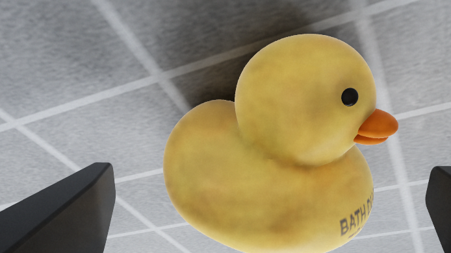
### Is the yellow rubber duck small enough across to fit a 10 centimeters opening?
Yes.

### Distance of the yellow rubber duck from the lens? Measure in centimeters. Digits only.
8.4

